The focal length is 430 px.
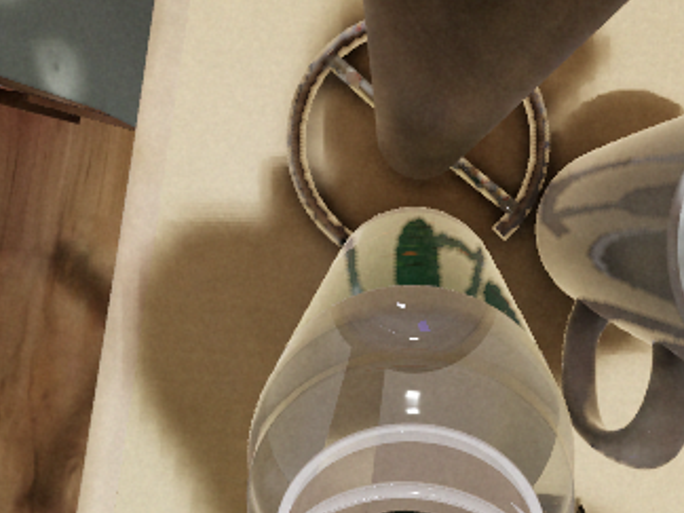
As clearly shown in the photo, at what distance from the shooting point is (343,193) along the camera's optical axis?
0.228 metres

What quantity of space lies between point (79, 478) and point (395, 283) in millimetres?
1279

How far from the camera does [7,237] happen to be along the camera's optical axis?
1.118 meters

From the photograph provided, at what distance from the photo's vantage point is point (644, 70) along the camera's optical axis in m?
0.198

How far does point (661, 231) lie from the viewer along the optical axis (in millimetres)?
98

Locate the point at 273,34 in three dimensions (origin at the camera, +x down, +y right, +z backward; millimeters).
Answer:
(-117, -33, -224)

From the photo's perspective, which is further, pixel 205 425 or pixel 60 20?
pixel 60 20

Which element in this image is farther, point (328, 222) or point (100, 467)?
point (100, 467)

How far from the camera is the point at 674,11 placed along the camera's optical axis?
0.629ft

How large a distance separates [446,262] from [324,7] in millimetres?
166

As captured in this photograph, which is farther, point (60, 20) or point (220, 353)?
point (60, 20)

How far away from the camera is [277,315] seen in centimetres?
24.0

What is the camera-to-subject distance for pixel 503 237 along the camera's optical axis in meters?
0.211

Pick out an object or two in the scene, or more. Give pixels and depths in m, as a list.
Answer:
- round metal holder [355, 79]: 0.209 m

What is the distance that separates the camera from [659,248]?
9.9 centimetres

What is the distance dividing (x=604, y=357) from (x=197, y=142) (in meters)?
0.243

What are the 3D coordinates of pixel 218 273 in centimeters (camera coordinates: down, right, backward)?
(0.6, -5.9, -24.2)

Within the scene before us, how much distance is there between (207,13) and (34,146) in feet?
3.457
